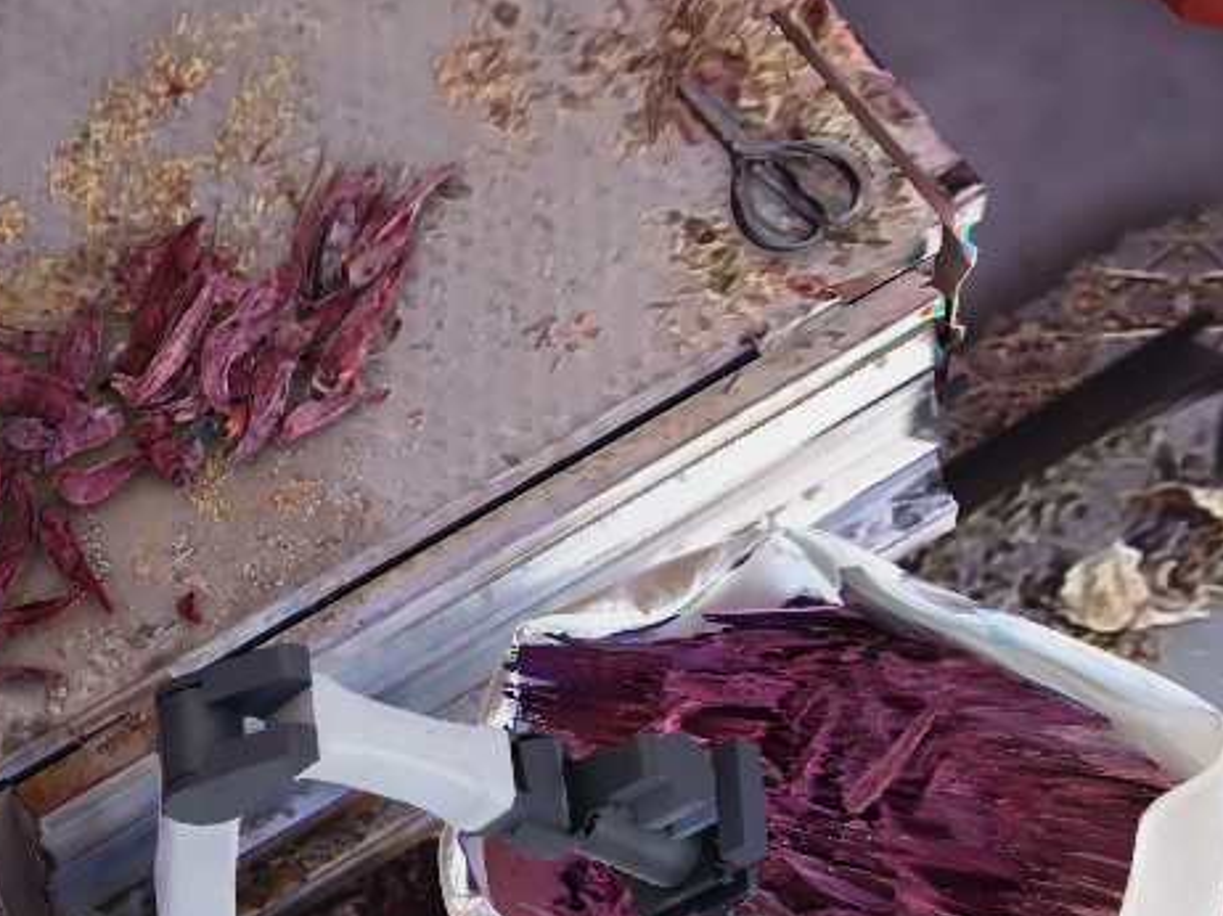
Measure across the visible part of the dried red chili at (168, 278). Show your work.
Real size ≈ 15.0 cm
Endpoints: (121, 372), (201, 214)
Apparent size = sqrt((201 - 121)^2 + (372 - 214)^2) = 177 px
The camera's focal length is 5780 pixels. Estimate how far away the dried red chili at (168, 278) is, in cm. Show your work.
Depth = focal length * real size / apparent size = 5780 * 15.0 / 177 = 489.8 cm
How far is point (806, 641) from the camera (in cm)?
444.6
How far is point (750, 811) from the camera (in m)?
4.178
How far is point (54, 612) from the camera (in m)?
4.540
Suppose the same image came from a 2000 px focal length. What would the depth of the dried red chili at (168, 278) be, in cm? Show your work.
Depth = focal length * real size / apparent size = 2000 * 15.0 / 177 = 169.5 cm
